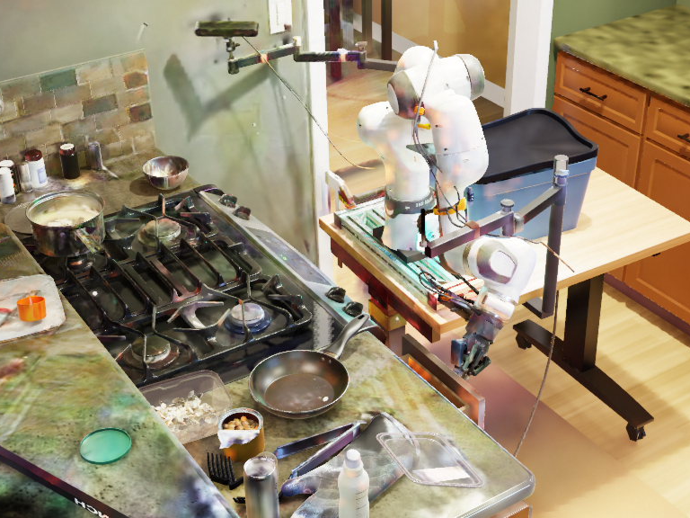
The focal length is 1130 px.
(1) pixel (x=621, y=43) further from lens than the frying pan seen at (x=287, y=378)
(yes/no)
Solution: yes
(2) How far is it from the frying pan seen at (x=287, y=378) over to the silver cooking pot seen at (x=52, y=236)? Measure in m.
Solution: around 0.68 m
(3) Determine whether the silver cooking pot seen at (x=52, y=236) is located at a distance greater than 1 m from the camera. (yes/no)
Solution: yes
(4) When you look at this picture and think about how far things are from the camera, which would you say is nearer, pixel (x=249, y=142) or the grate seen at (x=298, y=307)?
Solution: the grate seen at (x=298, y=307)
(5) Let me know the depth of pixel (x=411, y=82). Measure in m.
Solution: around 2.40 m
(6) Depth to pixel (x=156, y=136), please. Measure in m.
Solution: around 3.25 m
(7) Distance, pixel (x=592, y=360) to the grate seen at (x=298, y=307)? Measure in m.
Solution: around 1.38 m
